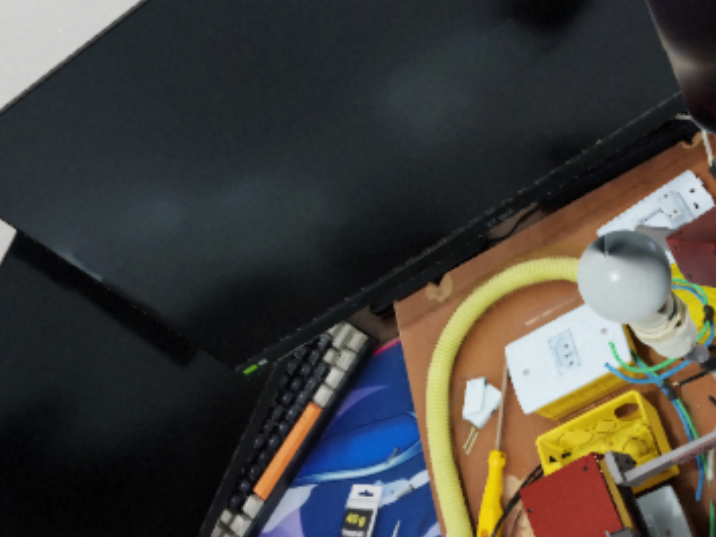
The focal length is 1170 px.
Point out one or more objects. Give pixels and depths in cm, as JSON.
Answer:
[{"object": "yellow conduit", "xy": [538, 268], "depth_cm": 119.3}, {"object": "desk lamp", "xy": [639, 276], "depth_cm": 73.4}]

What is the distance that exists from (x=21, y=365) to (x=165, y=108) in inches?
14.33

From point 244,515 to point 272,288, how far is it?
0.36m

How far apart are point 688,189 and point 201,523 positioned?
608mm

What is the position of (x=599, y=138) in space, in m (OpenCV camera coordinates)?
(0.206, -0.111, 0.983)

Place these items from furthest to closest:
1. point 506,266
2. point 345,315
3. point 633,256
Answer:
point 506,266
point 345,315
point 633,256

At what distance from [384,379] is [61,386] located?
34.5cm

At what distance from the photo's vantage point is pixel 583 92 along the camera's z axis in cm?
94.4

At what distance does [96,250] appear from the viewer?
1.01 metres

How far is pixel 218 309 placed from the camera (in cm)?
108.3

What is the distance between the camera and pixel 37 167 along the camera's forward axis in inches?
37.04

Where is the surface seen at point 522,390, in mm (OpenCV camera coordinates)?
(156, 115, 1110)

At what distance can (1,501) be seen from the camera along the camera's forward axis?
1.15m

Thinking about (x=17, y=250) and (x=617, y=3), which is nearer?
(x=617, y=3)

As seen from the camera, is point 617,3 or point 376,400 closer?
point 617,3

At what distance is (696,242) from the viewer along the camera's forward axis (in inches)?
34.43

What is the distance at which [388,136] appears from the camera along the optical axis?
0.96 meters

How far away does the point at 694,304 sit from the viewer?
1.09 metres
